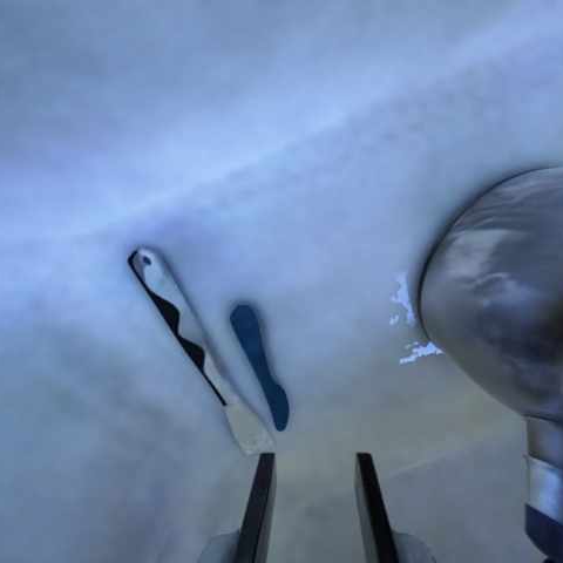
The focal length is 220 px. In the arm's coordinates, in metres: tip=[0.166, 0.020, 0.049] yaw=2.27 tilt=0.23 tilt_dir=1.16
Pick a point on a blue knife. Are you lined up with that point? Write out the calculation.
Blue knife: pixel (252, 338)
Spot straight below the gripper: (302, 326)
Offset right in the picture ≈ -0.045 m
Offset up in the picture ≈ -0.002 m
Picture right, in the arm's axes = (cos(yaw), sin(yaw)) = (cos(2.27), sin(2.27)) = (-0.644, 0.765)
Picture up, in the arm's axes = (-sin(yaw), cos(yaw)) = (-0.765, -0.644)
Move = offset right × picture right + offset up × picture up = -0.045 × (-0.644, 0.765) + (-0.002) × (-0.765, -0.644) = (0.031, -0.033) m
New position = tip + move = (0.166, 0.020) + (0.031, -0.033) = (0.197, -0.013) m
Distance to move = √(0.031² + (-0.033)²) = 0.045 m
Lined up (within 0.02 m)? 0.045 ≥ 0.02, so no
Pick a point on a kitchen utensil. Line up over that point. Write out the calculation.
Kitchen utensil: pixel (151, 283)
Spot straight below the gripper: (302, 326)
Offset right in the picture ≈ -0.113 m
Offset up in the picture ≈ 0.053 m
Picture right, in the arm's axes = (cos(yaw), sin(yaw)) = (cos(2.27), sin(2.27)) = (-0.644, 0.765)
Picture up, in the arm's axes = (-sin(yaw), cos(yaw)) = (-0.765, -0.644)
Move = offset right × picture right + offset up × picture up = -0.113 × (-0.644, 0.765) + 0.053 × (-0.765, -0.644) = (0.032, -0.121) m
New position = tip + move = (0.166, 0.020) + (0.032, -0.121) = (0.198, -0.101) m
Distance to move = √(0.032² + (-0.121)²) = 0.125 m
Lined up to begin with (within 0.02 m)? 0.125 ≥ 0.02, so no
